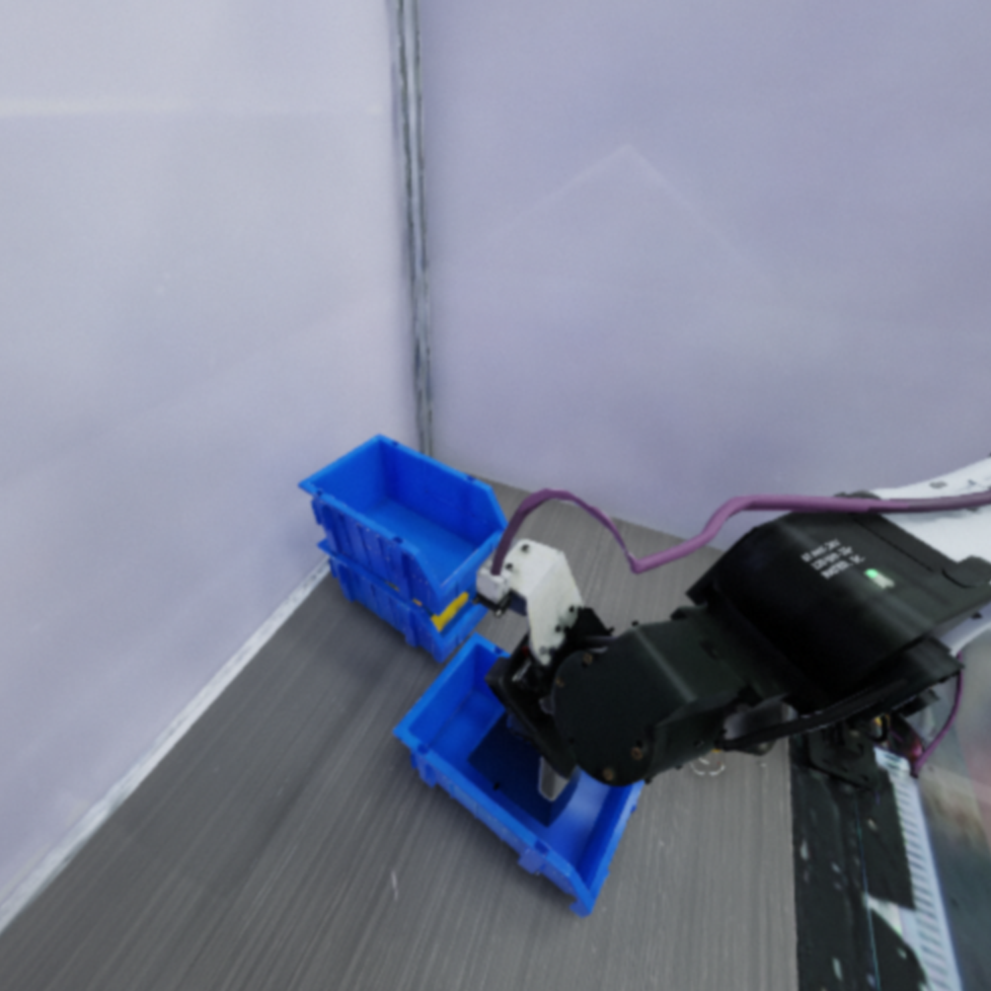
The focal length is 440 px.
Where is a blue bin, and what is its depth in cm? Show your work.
Pixel: (432, 509)
Opposite edges: (364, 565), (435, 460)
Size in the image = sqrt((435 - 364)^2 + (565 - 460)^2) = 127 px
Real size: about 17.5 cm
Distance from the camera = focal length * real size / size in the image = 440 * 17.5 / 127 = 60.6 cm
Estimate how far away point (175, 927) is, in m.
0.438
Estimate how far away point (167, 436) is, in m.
0.472
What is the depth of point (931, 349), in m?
0.551
